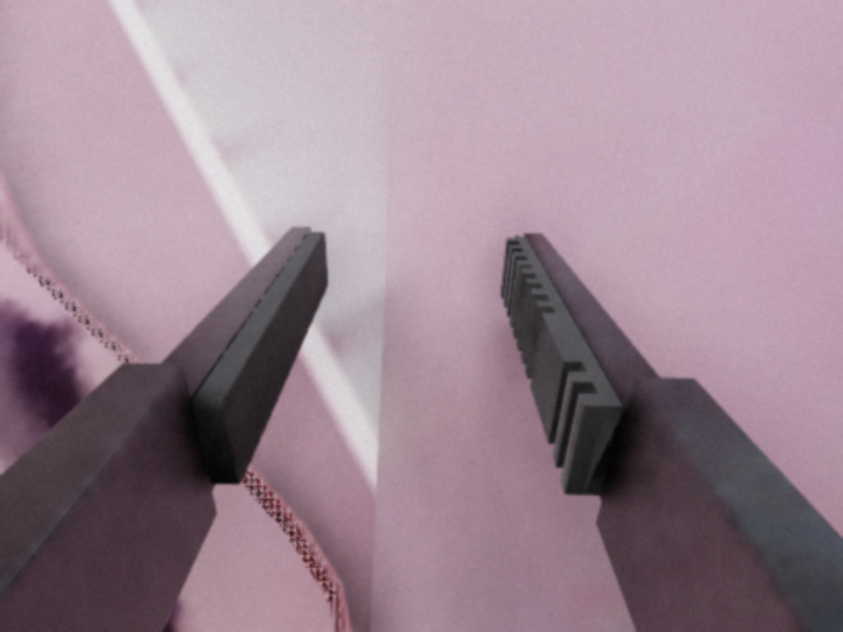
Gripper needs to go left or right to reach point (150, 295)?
Point (150, 295)? left.

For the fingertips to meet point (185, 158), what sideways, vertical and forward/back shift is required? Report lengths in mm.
59 mm to the left, 14 mm up and 35 mm forward in the gripper frame.

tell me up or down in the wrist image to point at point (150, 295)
Go down to aim at point (150, 295).

